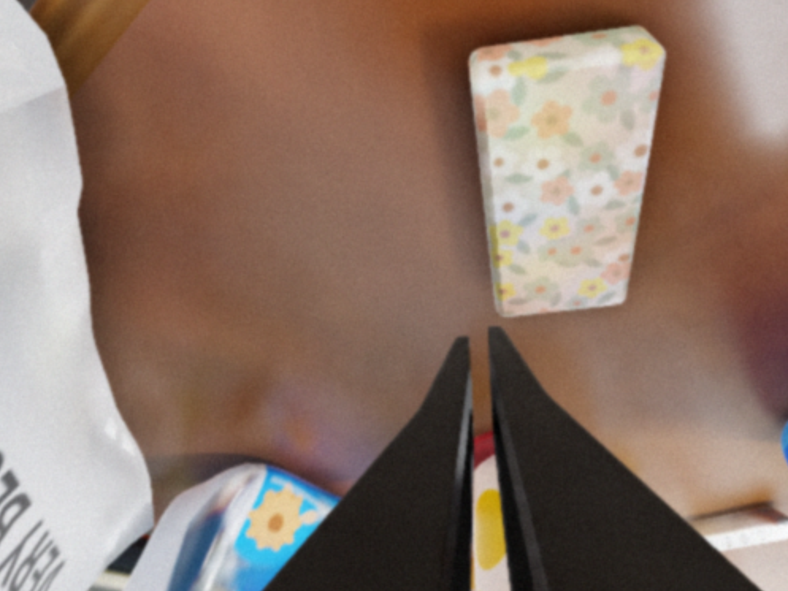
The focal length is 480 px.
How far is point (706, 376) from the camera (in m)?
0.274
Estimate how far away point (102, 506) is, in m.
0.254
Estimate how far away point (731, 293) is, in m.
0.227
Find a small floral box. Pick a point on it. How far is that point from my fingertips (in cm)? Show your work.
Where the fingertips would meet: at (480, 354), depth ≈ 11.6 cm
Small floral box: at (535, 154), depth ≈ 14.8 cm
Ahead = object depth − fingertip depth = 14.8 − 11.6 = 3.2 cm
Right of the fingertips ≈ 1.9 cm
Down from the fingertips ≈ -5.4 cm
Distance = √(ahead² + right² + down²) = √(3.2² + 1.9² + (-5.4)²) = 6.6 cm
